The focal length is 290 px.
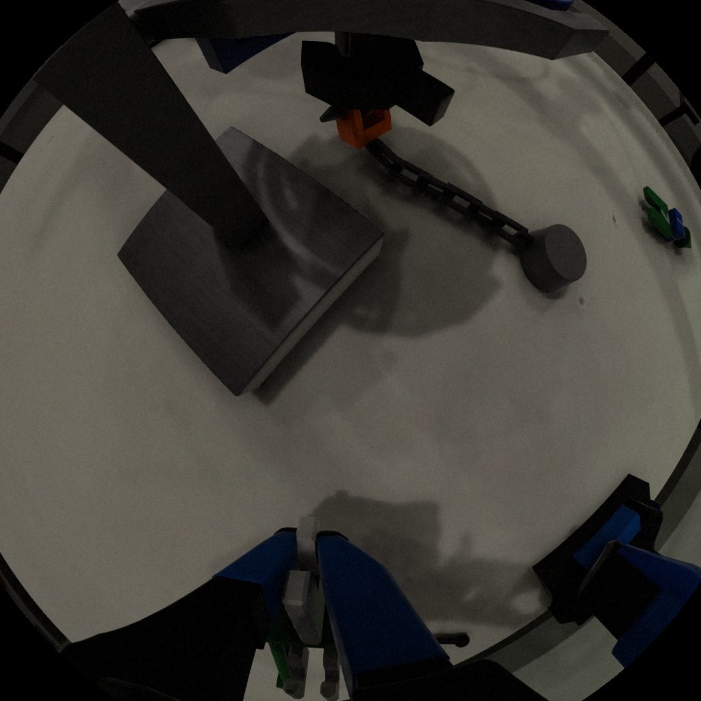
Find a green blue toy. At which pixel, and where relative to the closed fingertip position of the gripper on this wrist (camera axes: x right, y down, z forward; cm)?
[649, 215], offset (22.2, -15.8, 3.7)

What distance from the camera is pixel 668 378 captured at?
0.13 metres

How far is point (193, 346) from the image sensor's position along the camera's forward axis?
10.3 centimetres

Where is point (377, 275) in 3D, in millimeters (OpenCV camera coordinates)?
(12, -34, 129)

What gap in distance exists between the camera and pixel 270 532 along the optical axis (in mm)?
132

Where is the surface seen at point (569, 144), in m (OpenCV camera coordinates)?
(0.155, -0.146, 0.126)

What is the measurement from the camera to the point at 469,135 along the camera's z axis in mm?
127

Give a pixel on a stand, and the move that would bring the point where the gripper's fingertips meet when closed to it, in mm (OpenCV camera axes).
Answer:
(228, 291), offset (-47, -81, 25)

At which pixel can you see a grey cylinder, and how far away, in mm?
(547, 254), 108 mm

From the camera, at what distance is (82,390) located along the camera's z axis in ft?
0.43

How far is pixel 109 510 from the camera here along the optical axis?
0.13 meters

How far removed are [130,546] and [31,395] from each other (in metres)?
0.15

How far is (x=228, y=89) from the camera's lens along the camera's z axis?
0.419 feet

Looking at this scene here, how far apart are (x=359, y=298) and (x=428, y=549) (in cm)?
14.0

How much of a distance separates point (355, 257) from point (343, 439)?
0.266 ft

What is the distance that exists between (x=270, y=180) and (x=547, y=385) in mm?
166

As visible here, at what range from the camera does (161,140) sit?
39 millimetres
